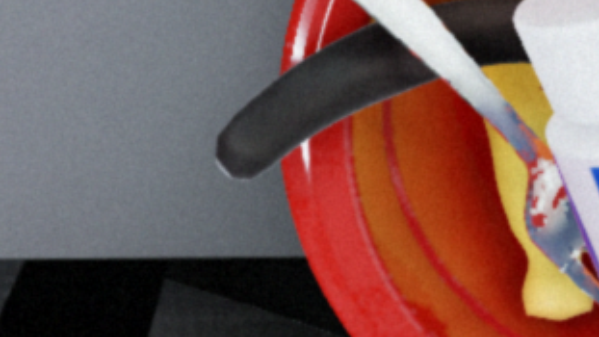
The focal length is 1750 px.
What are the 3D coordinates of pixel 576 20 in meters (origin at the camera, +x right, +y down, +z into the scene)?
(0.049, -0.026, 0.315)

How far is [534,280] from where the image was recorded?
388 mm

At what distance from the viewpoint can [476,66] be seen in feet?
1.112

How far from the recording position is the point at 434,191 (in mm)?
390

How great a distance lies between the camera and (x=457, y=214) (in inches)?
15.55

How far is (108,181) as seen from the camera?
0.422m

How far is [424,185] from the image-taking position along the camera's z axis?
38.7 cm

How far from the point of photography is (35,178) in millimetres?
423

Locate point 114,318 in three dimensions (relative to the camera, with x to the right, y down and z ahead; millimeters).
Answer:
(-102, 83, 961)

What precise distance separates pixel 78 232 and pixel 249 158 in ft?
0.341

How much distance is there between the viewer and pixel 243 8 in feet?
1.326

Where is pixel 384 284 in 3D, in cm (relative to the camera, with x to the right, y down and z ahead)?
(1.8, 2.4, 37.1)

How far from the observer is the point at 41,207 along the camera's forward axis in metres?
0.425
